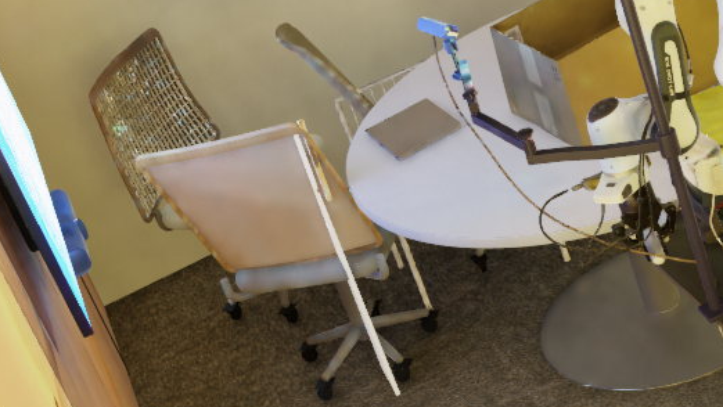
Q: Straight-line distance, the laptop at 389,134 to the chair at 245,230? No need to be exact. Write numbers in words.
A: Forty-seven centimetres
Q: how far away is the spot at pixel 251,276 from the camera in this shot
No need to be exact. Write numbers in words.
A: Four hundred eighty centimetres
Q: Q: distance between the spot at pixel 11,278 and the spot at pixel 575,288? No need to be exact. Write numbers in words.
A: Two hundred nineteen centimetres
Q: What depth would a depth sensor at the camera report for the chair at 245,230? No need to be exact. Write numbers in words.
A: Four hundred sixty-seven centimetres
Q: Estimate the camera's range to the laptop at 389,134. No need to be exact. Write numbers in words.
A: Four hundred sixty-one centimetres
Q: Tell me: the spot at pixel 567,182 or the spot at pixel 11,278, which is nearer the camera?
A: The spot at pixel 11,278
Q: If I drew a straight line from the spot at pixel 340,400 to the spot at pixel 722,276, how long would it be? No need to be exact. Write numbers in words.
A: One hundred seventy-two centimetres
Q: Need depth of the spot at pixel 340,400 from the camera. No need to be exact. Write numbers in words.
A: Four hundred ninety-six centimetres
